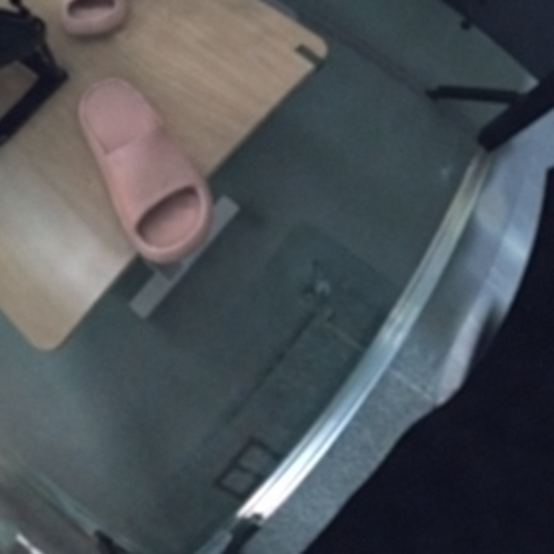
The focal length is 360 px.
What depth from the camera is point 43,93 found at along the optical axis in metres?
0.380

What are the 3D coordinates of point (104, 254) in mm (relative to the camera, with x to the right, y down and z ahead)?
(-200, -22, 392)

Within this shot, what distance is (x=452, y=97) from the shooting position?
1.147 m

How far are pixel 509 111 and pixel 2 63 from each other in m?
1.446

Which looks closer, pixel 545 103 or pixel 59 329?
pixel 59 329

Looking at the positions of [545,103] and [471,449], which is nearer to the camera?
[471,449]

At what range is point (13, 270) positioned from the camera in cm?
36.7

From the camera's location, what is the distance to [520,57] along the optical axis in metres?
1.411

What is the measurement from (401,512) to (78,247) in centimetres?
88.4

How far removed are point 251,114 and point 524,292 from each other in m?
1.181

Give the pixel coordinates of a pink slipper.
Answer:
(150, 212)

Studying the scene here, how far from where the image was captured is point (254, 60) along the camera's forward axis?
0.454 m

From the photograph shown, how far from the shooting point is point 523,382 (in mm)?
870

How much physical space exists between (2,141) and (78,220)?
17.1 cm

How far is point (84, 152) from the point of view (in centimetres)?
39.7

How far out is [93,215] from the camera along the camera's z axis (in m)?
0.393

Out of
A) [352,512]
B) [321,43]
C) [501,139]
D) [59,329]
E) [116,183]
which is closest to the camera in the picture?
[116,183]

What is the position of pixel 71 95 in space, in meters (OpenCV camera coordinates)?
(-0.283, -0.244, 0.400)
